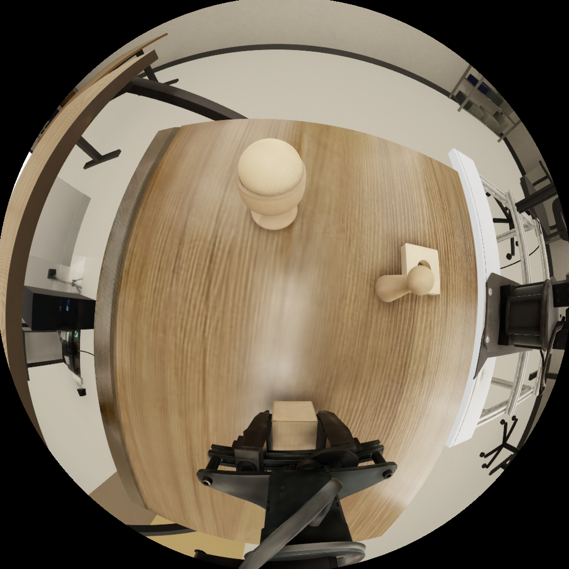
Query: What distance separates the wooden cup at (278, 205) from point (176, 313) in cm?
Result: 12.7
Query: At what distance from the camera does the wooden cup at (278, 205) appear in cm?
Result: 12.1
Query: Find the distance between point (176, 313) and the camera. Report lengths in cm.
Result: 16.0
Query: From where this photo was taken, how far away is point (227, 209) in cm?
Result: 17.3
